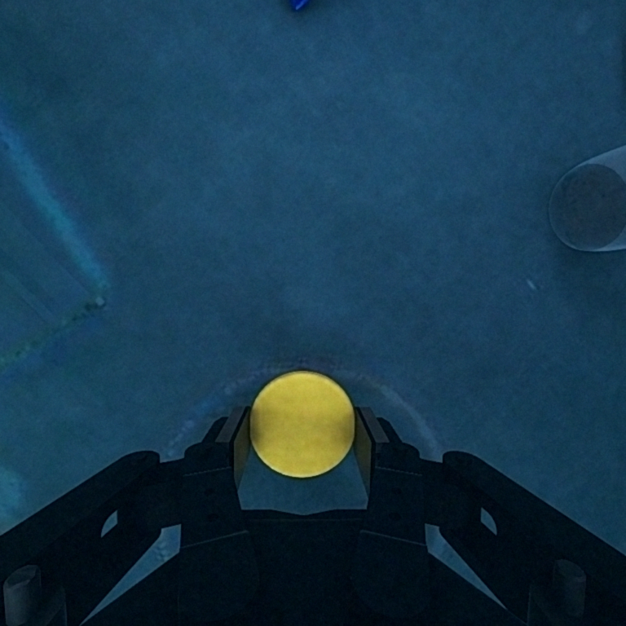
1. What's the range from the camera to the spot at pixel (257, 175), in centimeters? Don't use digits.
twenty-two centimetres
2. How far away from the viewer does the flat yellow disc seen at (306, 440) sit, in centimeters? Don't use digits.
fifteen centimetres
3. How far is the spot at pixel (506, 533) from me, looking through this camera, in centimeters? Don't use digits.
eight centimetres
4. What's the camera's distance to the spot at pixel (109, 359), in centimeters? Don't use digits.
twenty-two centimetres
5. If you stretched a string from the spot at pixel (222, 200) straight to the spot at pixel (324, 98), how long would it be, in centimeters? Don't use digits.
ten centimetres
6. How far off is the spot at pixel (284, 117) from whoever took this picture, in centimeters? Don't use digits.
twenty-two centimetres
